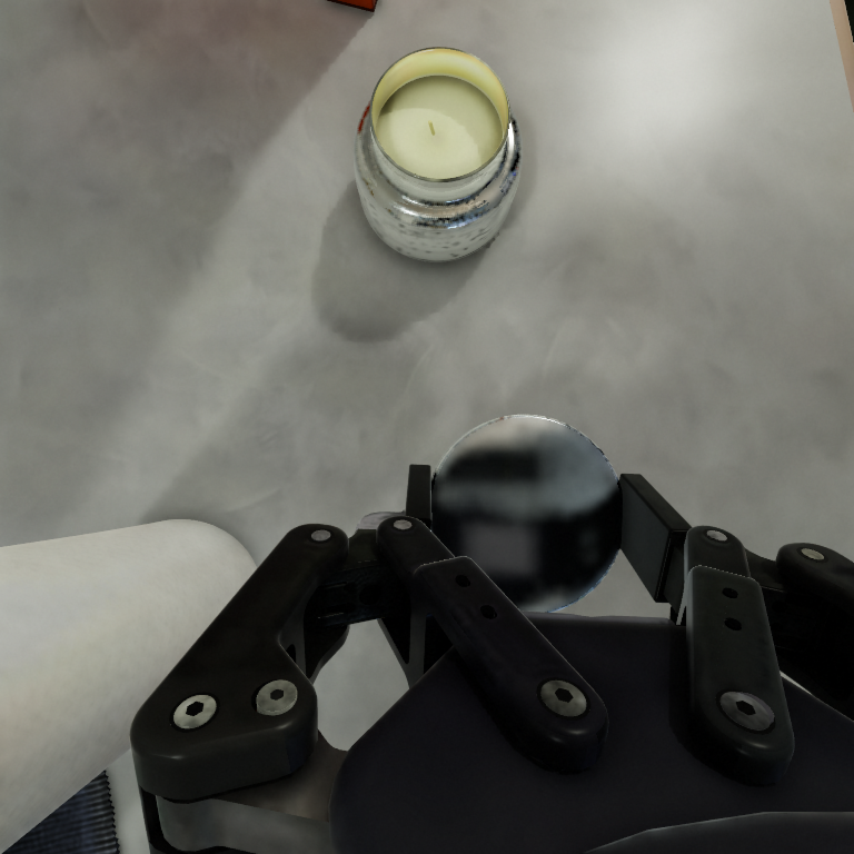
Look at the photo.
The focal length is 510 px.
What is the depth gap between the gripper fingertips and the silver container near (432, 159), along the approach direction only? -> 9.7 centimetres
